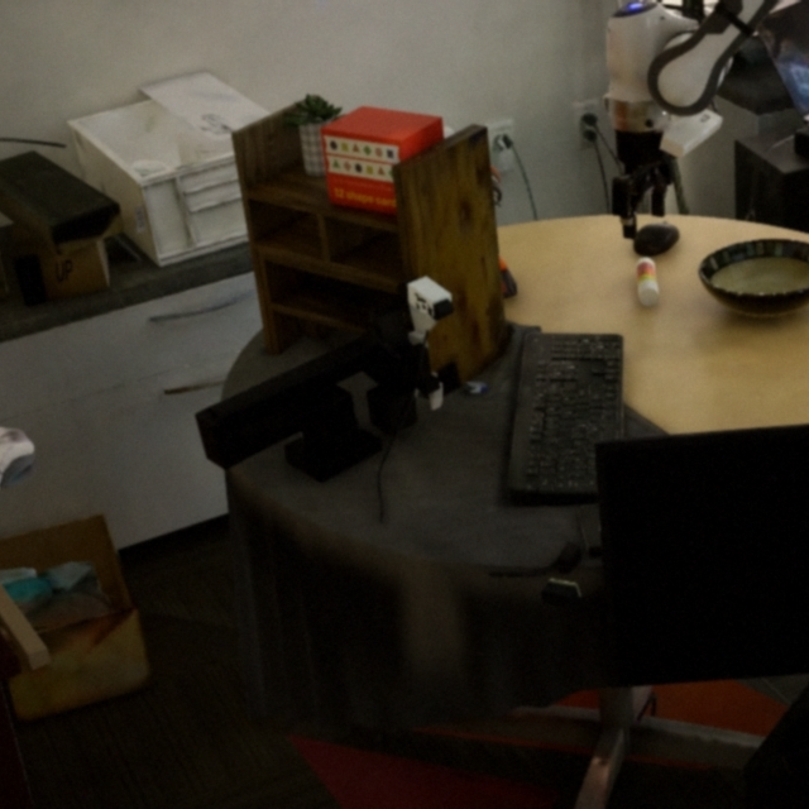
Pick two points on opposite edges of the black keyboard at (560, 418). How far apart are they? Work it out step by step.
Physical size ≈ 14.2 cm
Opposite edges: (517, 413), (622, 425)
Size in pixels = √((622 - 517)² + (425 - 413)²) = 106 px
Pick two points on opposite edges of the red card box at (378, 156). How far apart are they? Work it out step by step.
Physical size ≈ 14.2 cm
Opposite edges: (371, 209), (385, 108)
Size in pixels = √((385 - 371)² + (209 - 108)²) = 102 px
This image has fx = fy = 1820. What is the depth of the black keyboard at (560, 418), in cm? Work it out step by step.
Depth = focal length · physical size / size in pixels = 1820 · 14.2 / 106 = 243.8 cm
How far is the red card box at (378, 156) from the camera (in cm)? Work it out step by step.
Depth = focal length · physical size / size in pixels = 1820 · 14.2 / 102 = 253.4 cm
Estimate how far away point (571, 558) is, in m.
2.112
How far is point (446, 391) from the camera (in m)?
2.502
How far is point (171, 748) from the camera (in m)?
3.056
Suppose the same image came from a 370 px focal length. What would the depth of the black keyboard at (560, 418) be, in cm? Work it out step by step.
Depth = focal length · physical size / size in pixels = 370 · 14.2 / 106 = 49.6 cm
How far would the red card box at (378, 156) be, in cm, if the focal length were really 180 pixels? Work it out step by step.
Depth = focal length · physical size / size in pixels = 180 · 14.2 / 102 = 25.1 cm
